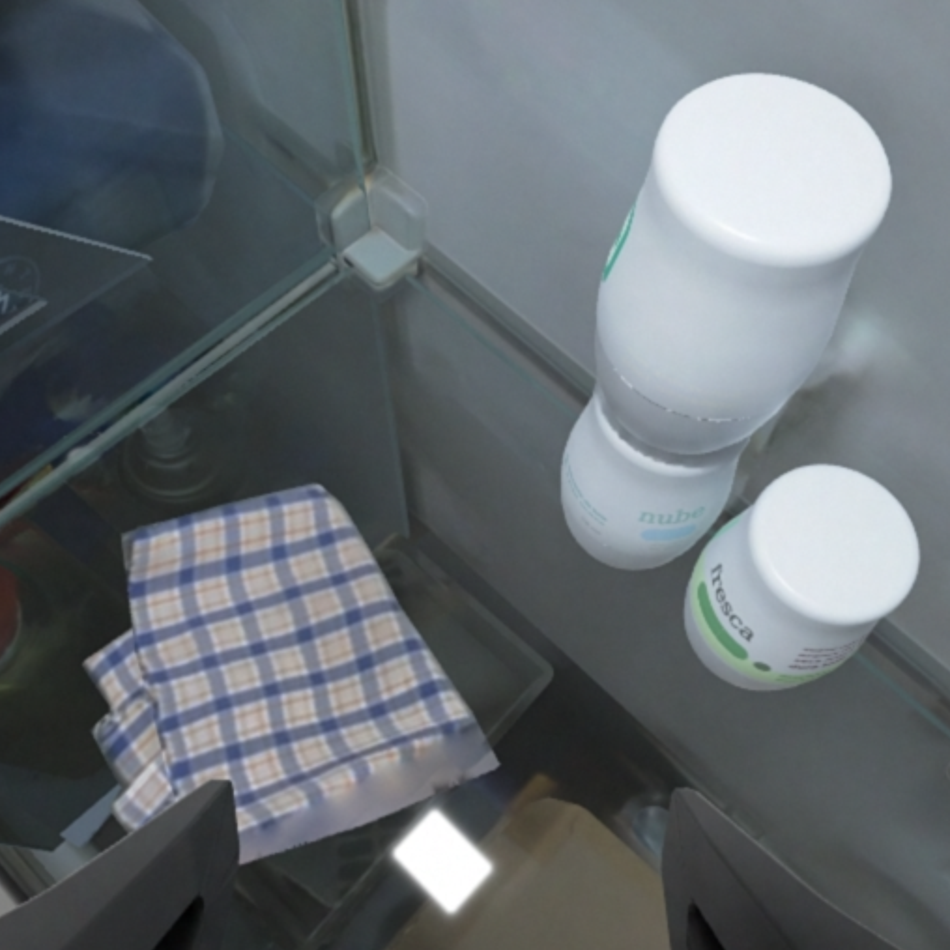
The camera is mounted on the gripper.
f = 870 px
left/right shift for the white roll-on bottle seen at [775, 597] (inches) = right: 3.1
the blue checked cloth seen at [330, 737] horizontal side vs hand = left
the spot at [664, 150] left/right of gripper = right
the spot at [197, 569] left/right from fingers (inches) = left: 3.7
distance camera to the white roll-on bottle seen at [775, 597] (inches) = 9.0
the spot at [249, 711] offset from gripper (L/R) (inches) = left: 2.9
